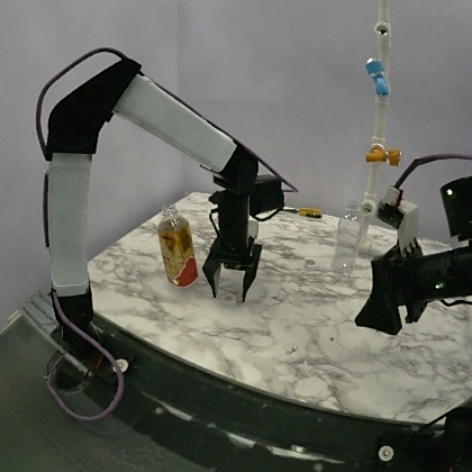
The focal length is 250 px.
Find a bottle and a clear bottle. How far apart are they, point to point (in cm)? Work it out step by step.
Bottle: at (182, 268), depth: about 50.1 cm
Clear bottle: at (348, 230), depth: about 50.7 cm
Offset in the image plane: about 36.5 cm
Depth offset = 50.7 - 50.1 = 0.6 cm
Distance = sqrt(offset in the image plane^2 + depth offset^2) = sqrt(36.5^2 + 0.6^2) = 36.5 cm
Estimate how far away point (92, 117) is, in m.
0.205
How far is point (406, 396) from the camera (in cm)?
30.0
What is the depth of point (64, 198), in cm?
24.0
